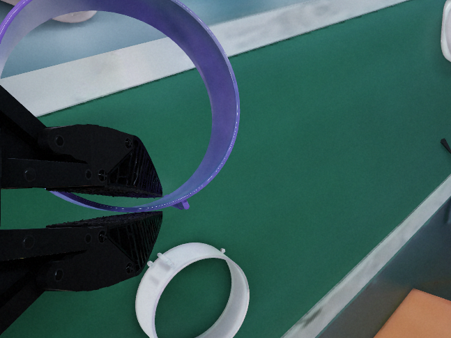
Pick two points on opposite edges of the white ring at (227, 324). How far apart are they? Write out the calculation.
True size ≈ 13.2 cm
Edge pixels: (139, 283), (243, 318)
Apparent size = sqrt((243 - 139)^2 + (318 - 283)^2) = 110 px
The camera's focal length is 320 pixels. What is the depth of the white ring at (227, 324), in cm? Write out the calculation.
Distance from the camera = focal length * true size / apparent size = 320 * 13.2 / 110 = 38.4 cm
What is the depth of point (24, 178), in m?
0.092
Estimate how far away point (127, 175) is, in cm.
14.5
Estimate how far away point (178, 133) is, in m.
0.381
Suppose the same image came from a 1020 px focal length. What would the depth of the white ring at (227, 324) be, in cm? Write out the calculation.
Distance from the camera = focal length * true size / apparent size = 1020 * 13.2 / 110 = 122.4 cm
